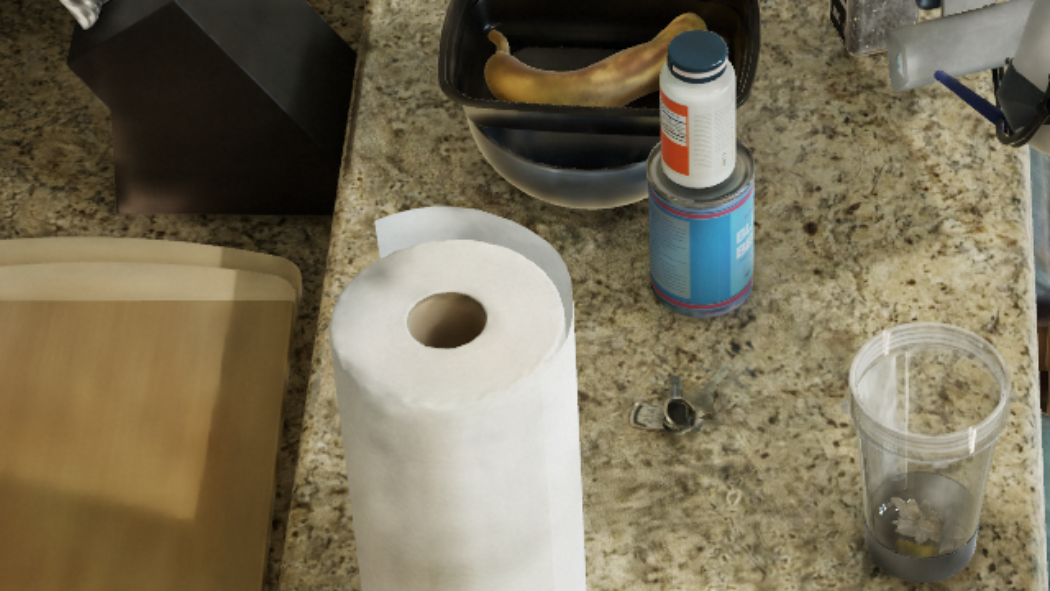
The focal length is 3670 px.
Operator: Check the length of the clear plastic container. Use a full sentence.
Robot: The longest measurement of the clear plastic container is around 0.17 m.
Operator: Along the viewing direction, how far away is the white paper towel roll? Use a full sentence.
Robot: From the look of it, the white paper towel roll is 2.14 m from the camera.
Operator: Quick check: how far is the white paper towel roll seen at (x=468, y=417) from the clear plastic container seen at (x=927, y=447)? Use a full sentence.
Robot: The 3D distance between the white paper towel roll seen at (x=468, y=417) and the clear plastic container seen at (x=927, y=447) comes to 0.31 m.
